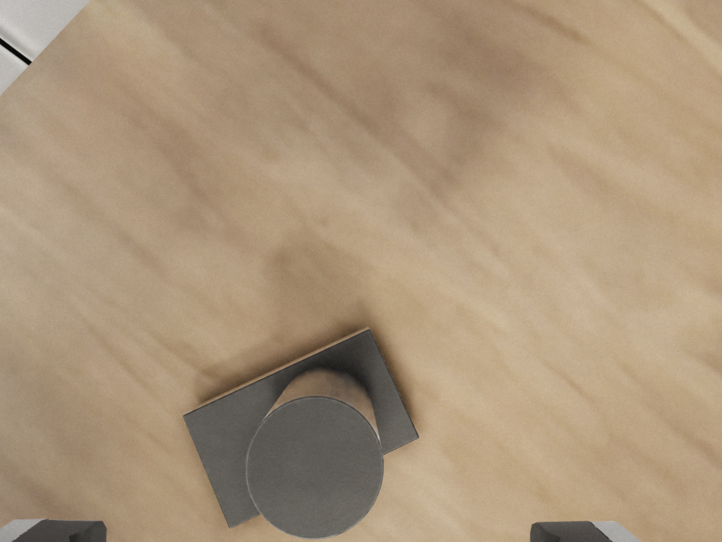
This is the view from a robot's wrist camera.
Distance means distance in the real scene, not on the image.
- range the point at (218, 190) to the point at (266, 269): 1.6 inches
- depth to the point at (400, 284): 7.3 inches
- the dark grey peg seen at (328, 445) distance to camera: 4.5 inches
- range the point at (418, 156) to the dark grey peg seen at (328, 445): 5.0 inches
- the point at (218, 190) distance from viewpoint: 7.3 inches
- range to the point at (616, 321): 7.3 inches
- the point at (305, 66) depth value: 7.5 inches
